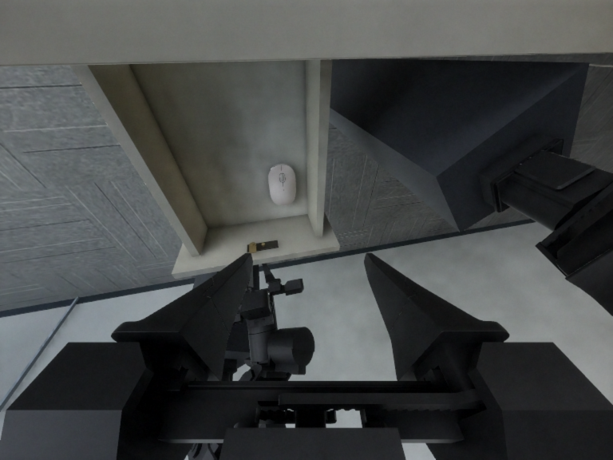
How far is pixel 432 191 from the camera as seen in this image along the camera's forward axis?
265 millimetres

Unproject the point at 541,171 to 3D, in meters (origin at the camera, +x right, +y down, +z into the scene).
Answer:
(0.220, -0.055, 0.180)

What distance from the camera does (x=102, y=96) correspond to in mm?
215

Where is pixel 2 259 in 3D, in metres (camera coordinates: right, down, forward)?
(-1.499, 0.144, 0.952)

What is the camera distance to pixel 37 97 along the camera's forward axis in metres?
0.621

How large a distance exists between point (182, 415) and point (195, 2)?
0.626ft

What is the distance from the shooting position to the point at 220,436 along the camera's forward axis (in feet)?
0.226

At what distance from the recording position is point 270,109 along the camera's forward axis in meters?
0.332

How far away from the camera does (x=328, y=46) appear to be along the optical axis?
123mm

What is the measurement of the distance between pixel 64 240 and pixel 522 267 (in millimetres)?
2744

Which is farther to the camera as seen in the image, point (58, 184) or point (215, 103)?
point (58, 184)

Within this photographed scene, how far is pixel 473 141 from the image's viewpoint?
20.3cm

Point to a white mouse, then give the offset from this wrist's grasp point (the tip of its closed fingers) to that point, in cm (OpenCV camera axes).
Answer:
(286,180), offset (-4.2, -12.3, 25.4)

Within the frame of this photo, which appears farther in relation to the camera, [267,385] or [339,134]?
[339,134]

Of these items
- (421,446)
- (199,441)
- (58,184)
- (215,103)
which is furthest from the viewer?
(58,184)

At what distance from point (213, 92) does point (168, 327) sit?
352 mm

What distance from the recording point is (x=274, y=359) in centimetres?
32.3

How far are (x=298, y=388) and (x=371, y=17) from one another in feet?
0.670
